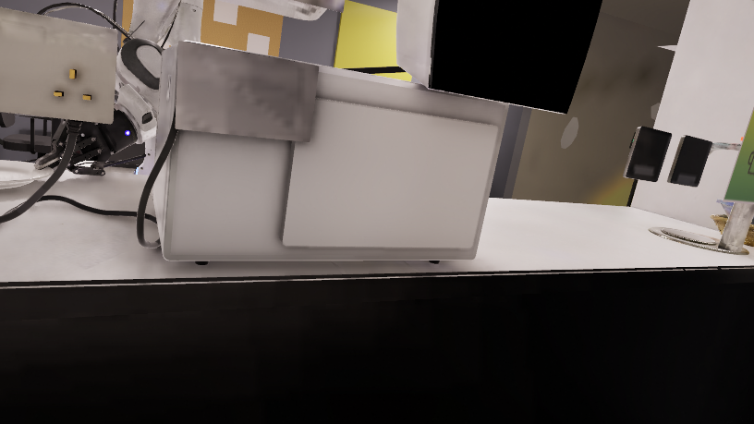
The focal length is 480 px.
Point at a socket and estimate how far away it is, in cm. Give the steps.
Location: (37, 59)
Edges: (6, 112), (17, 10)
Apparent span = √((17 − 6)² + (112 − 10)²) = 103 px
Actual span ≈ 8.6 cm
Distance from the camera = focal length × actual span ÷ apparent span = 480 × 8.6 ÷ 103 = 40.1 cm
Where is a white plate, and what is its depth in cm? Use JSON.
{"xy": [14, 177], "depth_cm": 79.9}
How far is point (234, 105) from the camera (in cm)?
49.0
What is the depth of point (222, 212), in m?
0.54
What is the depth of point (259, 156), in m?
0.54
